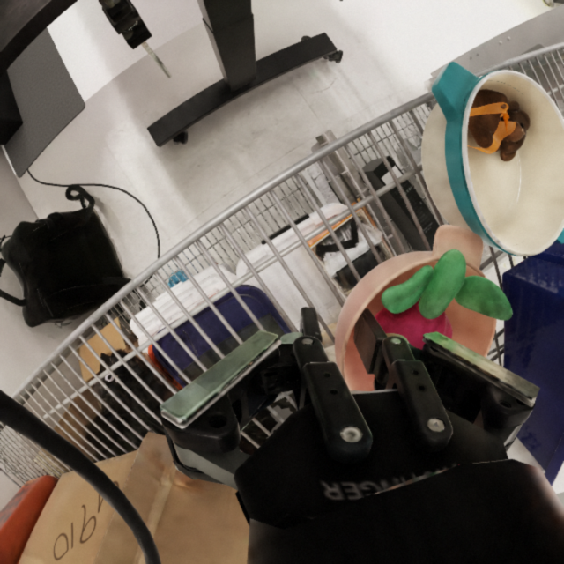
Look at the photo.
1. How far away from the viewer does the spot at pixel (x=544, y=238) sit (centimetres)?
15.0 cm
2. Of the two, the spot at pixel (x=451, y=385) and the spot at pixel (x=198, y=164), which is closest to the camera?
the spot at pixel (x=451, y=385)
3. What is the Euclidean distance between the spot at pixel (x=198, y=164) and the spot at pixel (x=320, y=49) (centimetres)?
52.2 cm
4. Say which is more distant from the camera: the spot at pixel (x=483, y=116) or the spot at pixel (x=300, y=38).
the spot at pixel (x=300, y=38)
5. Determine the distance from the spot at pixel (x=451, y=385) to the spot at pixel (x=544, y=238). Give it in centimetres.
14.4 cm
